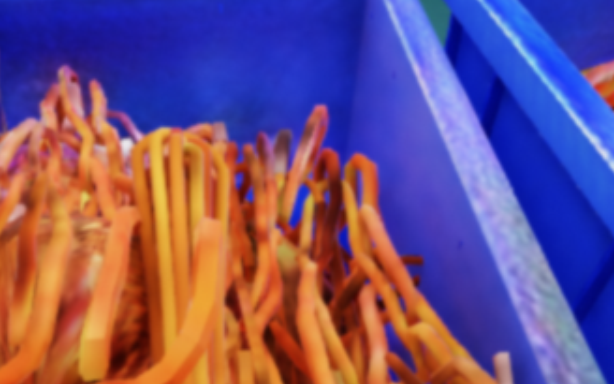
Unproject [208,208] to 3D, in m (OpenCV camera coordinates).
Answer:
(-0.032, 0.005, 0.205)

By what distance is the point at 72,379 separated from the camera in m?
0.16

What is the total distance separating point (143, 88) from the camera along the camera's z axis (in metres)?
0.34

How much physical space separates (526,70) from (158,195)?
5.98 inches

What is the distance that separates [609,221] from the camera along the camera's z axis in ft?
0.76

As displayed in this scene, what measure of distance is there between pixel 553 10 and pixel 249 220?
0.19 metres

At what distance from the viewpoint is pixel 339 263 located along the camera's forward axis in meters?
0.27

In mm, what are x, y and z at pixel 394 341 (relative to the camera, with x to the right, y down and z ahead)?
(41, 73, 326)

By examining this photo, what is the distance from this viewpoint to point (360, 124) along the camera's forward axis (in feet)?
1.18

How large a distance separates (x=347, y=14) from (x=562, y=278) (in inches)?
6.23

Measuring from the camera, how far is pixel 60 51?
31.8 cm

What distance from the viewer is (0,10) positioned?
297 millimetres

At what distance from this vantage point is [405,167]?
0.28 meters

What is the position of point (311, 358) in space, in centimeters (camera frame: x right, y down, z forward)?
(0.1, 5.4, 21.2)

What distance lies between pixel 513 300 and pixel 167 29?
0.21 meters

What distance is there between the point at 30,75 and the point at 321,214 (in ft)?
0.55

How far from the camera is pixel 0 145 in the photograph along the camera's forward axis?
238 mm
